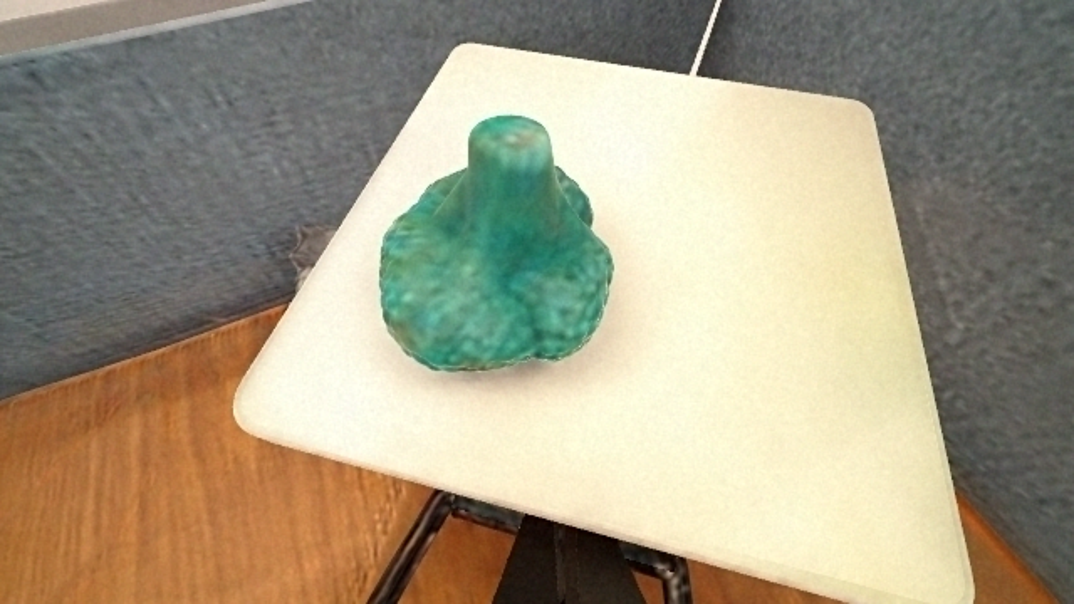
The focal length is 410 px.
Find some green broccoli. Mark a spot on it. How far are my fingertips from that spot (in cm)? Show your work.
Where the fingertips would meet: at (556, 525), depth ≈ 11.9 cm
Green broccoli: at (470, 272), depth ≈ 7.6 cm
Ahead = object depth − fingertip depth = 7.6 − 11.9 = -4.3 cm
Right of the fingertips ≈ -1.8 cm
Down from the fingertips ≈ -6.9 cm
Total distance = √(ahead² + right² + down²) = √((-4.3)² + (-1.8)² + (-6.9)²) = 8.3 cm
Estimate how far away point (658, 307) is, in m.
0.104
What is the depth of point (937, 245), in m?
0.159
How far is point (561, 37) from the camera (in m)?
0.186
